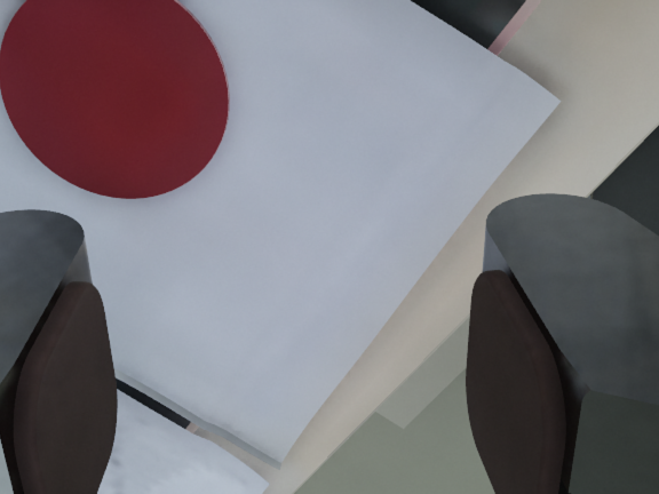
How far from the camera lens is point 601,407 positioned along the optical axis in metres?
0.10

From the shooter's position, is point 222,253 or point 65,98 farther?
point 222,253

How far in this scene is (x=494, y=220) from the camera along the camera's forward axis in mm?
136

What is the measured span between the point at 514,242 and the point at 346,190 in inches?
9.18

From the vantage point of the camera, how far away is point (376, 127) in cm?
34.7

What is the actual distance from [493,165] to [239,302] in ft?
0.39

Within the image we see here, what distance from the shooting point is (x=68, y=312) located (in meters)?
0.12

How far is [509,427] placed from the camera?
0.12 m

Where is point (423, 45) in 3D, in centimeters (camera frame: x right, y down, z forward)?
(3.2, -6.9, 32.6)

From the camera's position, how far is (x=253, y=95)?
1.137 feet

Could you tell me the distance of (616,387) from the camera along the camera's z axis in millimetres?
103

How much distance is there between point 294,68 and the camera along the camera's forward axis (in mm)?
339

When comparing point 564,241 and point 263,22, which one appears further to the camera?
point 263,22

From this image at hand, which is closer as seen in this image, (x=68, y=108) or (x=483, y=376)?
(x=483, y=376)

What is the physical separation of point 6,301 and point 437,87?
0.24 metres

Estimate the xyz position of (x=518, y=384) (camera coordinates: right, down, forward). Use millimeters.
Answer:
(23, 17, 117)

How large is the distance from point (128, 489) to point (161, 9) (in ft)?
0.78
